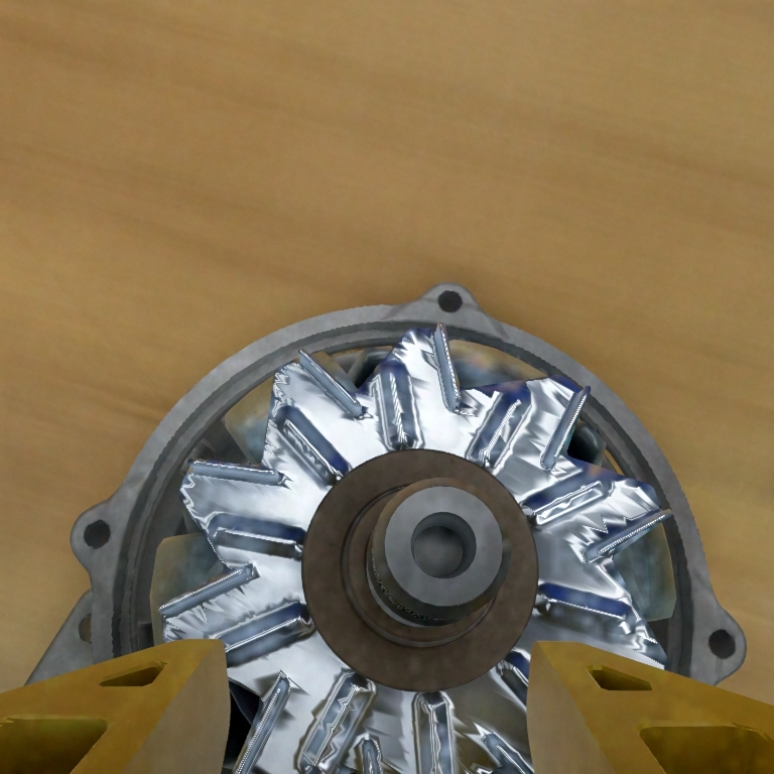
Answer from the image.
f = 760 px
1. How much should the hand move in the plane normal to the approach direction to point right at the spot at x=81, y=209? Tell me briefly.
Move the gripper 3.5 inches left and 1.0 inches up.
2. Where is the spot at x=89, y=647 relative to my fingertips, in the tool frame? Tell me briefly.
You'd move 2.8 inches left, 2.5 inches down and 2.9 inches forward.
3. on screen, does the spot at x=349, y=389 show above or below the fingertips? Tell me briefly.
The spot at x=349, y=389 appears above the fingertips in the photo.
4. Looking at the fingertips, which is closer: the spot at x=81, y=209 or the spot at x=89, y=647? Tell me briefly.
It would be the spot at x=89, y=647.
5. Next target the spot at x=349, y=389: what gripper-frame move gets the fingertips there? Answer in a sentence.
Move the gripper 0.2 inches left, 0.6 inches up and 2.1 inches forward.
